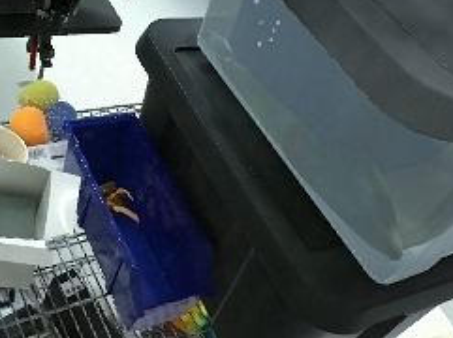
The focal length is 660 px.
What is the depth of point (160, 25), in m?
1.070
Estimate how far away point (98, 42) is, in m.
2.690
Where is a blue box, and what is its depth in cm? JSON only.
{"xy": [177, 263], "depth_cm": 102.6}
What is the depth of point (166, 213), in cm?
104.6
